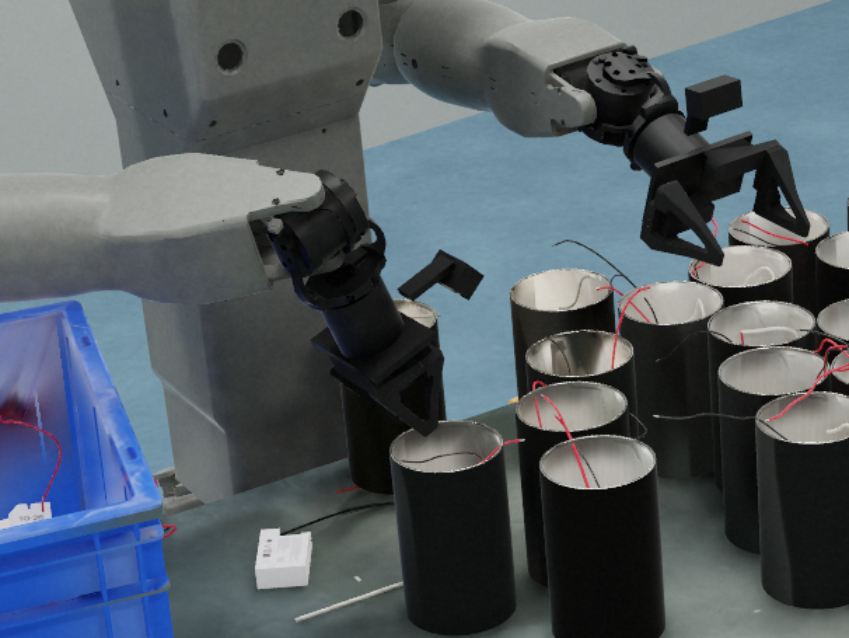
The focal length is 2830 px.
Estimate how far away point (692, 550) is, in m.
2.47
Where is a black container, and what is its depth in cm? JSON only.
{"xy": [457, 536], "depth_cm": 233.6}
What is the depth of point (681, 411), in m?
2.55
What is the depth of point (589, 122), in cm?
250.4
